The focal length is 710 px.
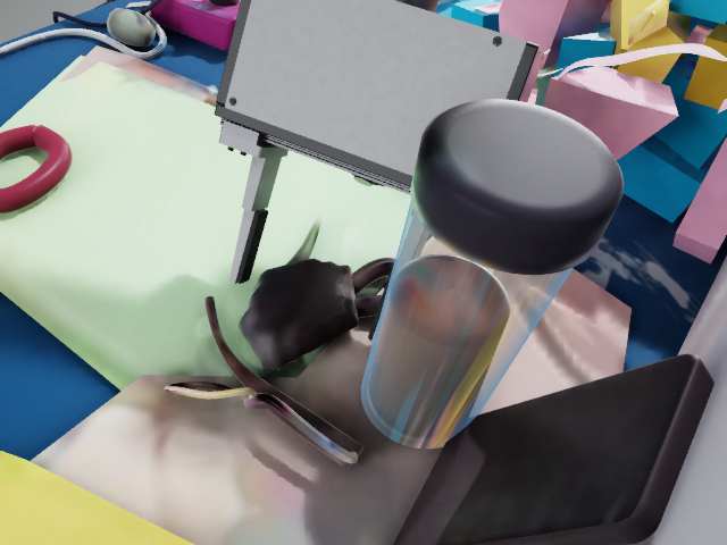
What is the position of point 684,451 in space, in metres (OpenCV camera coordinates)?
(0.097, 0.054, 0.213)

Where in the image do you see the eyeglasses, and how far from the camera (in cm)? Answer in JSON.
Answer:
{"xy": [349, 453], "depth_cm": 33.8}

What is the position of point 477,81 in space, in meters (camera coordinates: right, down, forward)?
(0.054, -0.091, 0.338)

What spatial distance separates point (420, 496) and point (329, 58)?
220 mm

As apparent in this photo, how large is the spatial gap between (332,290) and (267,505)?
13.0cm

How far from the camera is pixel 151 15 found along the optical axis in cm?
64.9

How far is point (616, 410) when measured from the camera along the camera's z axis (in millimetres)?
250

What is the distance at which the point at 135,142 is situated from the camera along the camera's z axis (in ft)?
1.710

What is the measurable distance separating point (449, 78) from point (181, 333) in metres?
0.203

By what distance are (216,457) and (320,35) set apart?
0.710ft

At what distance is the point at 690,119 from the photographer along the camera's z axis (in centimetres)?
49.1

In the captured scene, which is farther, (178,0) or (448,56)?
(178,0)

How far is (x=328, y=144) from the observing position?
36.6cm

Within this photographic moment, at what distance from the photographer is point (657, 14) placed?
1.506 feet

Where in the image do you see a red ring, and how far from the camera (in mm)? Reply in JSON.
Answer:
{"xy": [17, 200], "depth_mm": 450}

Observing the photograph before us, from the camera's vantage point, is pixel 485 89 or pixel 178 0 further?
pixel 178 0

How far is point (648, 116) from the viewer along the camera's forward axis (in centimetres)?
43.5

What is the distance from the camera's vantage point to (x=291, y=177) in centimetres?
51.1

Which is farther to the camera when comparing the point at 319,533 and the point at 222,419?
the point at 222,419
